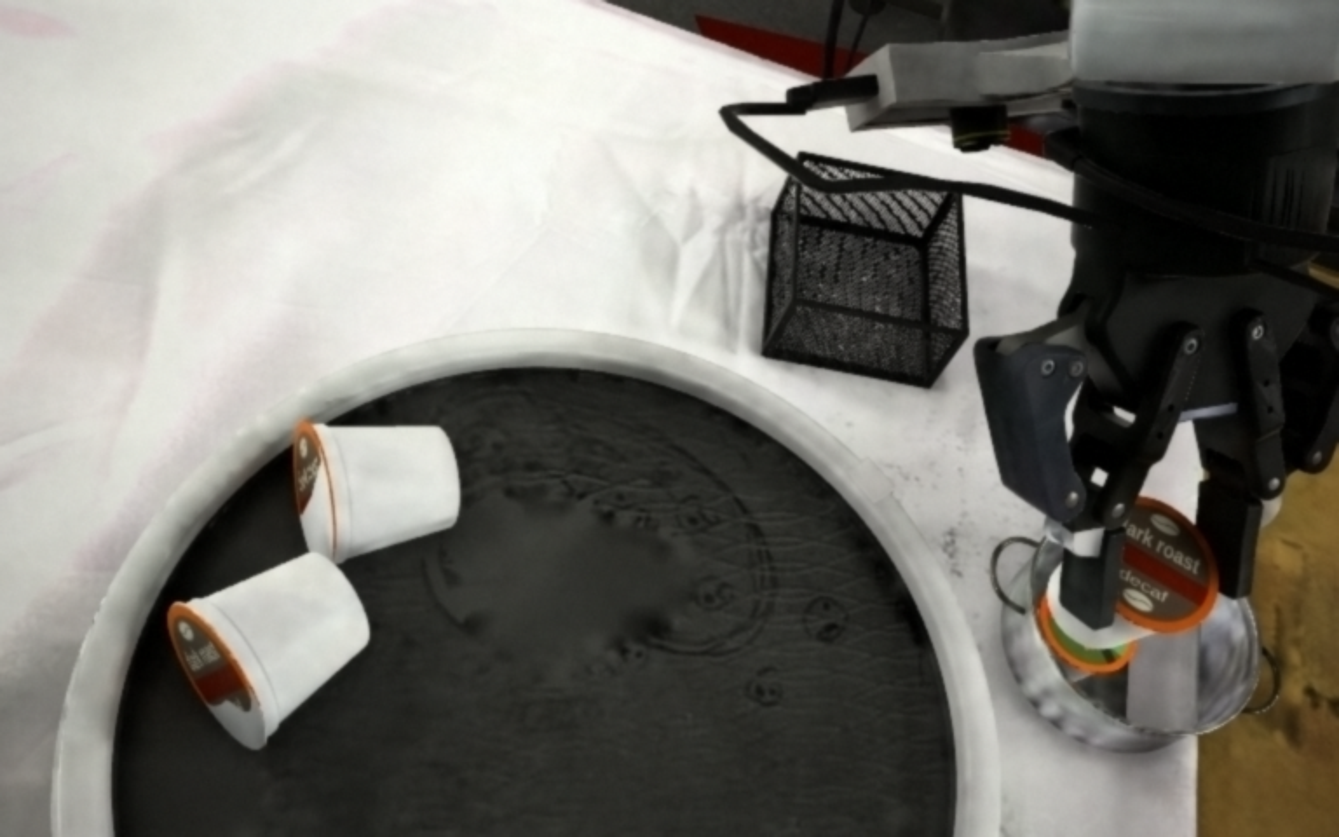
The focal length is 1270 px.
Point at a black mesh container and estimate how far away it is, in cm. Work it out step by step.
Location: (773, 333)
Opposite edges: (767, 271), (967, 294)
Apparent size = sqrt((967 - 767)^2 + (294 - 271)^2) = 201 px
Actual size ≈ 11.8 cm
Depth = focal length * actual size / apparent size = 1270 * 11.8 / 201 = 74.6 cm
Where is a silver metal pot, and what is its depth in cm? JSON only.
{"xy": [1233, 642], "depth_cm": 64.6}
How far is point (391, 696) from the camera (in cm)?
41.0
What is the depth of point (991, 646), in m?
0.658
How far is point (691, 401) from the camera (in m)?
0.490
